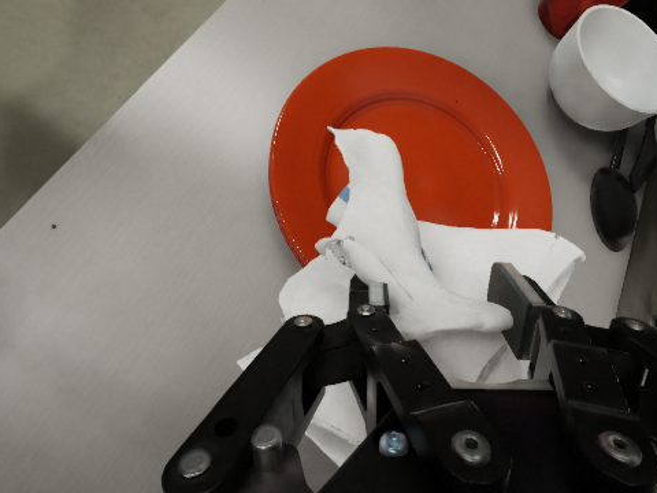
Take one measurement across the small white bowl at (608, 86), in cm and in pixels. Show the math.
True size ≈ 12.1 cm
Edges: (580, 16), (634, 124)
Apparent size = √((634 − 580)² + (124 − 16)²) = 121 px
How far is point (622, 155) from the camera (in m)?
0.46
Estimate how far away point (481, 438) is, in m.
0.07
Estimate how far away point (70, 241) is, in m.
0.28
